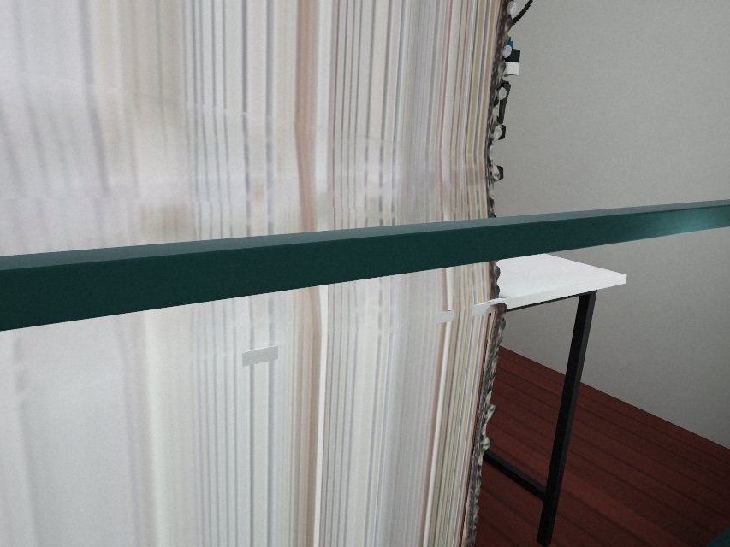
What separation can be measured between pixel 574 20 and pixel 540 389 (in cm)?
149.1

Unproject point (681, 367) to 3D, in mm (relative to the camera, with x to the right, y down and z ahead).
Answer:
(1147, 338, 1952)

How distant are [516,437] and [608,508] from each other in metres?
0.373

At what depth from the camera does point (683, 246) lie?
1.902 metres

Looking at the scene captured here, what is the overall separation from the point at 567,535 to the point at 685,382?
882mm

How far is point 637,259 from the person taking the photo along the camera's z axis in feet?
6.682

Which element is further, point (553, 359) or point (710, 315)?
point (553, 359)

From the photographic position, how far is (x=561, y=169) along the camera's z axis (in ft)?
7.374

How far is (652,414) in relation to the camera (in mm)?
2055

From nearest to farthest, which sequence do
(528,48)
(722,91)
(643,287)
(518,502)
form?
(518,502)
(722,91)
(643,287)
(528,48)

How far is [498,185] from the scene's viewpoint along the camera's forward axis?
252.3 centimetres

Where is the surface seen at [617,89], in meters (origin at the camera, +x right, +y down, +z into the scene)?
(0.955, -0.694, 2.025)

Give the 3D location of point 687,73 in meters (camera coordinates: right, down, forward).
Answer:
(1.095, -0.676, 1.830)

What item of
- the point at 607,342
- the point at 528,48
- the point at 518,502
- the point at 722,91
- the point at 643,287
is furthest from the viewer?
the point at 528,48

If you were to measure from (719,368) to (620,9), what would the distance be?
4.372 feet

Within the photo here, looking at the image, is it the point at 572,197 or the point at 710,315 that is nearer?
the point at 710,315

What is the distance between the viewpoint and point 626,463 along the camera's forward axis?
5.674ft

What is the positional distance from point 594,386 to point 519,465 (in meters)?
0.742

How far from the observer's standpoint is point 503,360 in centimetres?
245.7

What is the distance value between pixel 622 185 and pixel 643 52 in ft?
1.547

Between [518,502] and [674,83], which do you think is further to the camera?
[674,83]

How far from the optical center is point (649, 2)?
1.900m

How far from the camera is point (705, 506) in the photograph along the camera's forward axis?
1.553 meters
